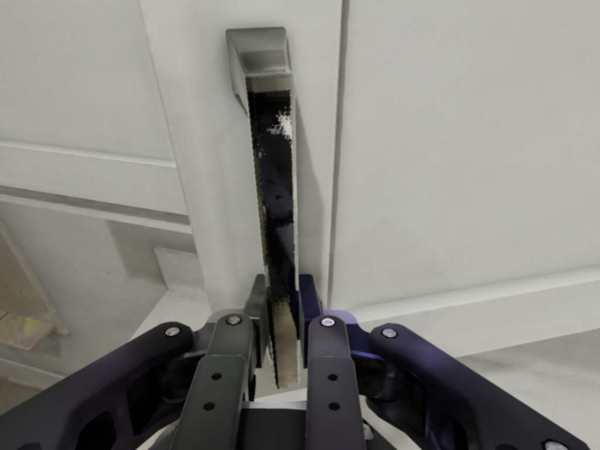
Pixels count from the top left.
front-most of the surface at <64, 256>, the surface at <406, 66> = the surface at <406, 66>
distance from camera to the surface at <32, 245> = 109.2 centimetres
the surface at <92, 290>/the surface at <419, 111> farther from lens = the surface at <92, 290>
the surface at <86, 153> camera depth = 37.4 centimetres
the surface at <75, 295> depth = 119.5 centimetres
